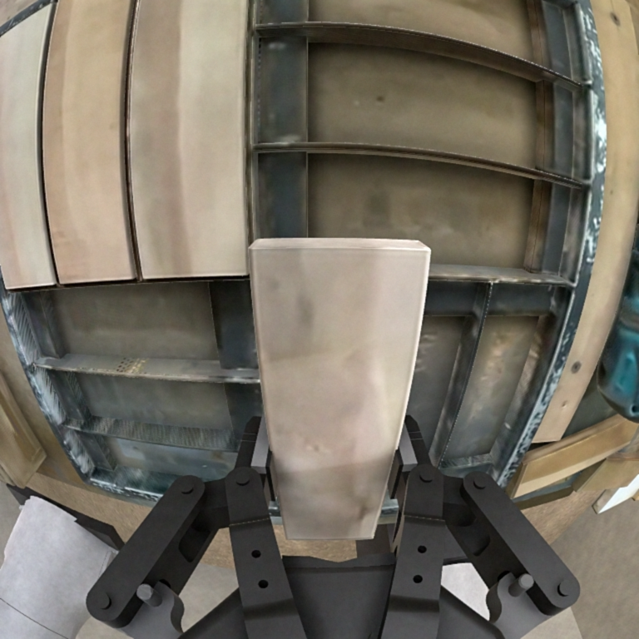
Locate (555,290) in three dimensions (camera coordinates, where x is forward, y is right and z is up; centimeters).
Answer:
(13.0, 11.8, 1.4)

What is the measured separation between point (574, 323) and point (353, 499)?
0.134m

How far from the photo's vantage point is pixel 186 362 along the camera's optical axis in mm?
150

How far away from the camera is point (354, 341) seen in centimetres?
8.7

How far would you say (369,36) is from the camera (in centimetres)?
8.6

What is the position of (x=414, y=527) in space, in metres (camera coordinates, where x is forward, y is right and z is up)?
(0.072, 0.026, -0.056)

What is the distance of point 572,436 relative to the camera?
0.601ft

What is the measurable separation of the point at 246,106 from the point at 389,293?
0.080m

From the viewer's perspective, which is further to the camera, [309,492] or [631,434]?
[631,434]

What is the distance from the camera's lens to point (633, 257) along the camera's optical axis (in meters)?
0.116

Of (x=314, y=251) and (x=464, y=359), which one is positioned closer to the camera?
(x=314, y=251)

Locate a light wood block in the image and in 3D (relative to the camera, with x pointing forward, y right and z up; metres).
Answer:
[324, 376], at (0.093, 0.001, -0.017)

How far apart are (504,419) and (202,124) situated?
22.1cm

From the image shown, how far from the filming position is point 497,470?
172 millimetres

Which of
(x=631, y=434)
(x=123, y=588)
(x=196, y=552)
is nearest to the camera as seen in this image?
(x=123, y=588)

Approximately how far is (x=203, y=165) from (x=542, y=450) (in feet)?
0.882

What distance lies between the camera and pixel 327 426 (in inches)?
3.99

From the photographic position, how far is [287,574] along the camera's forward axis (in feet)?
0.212
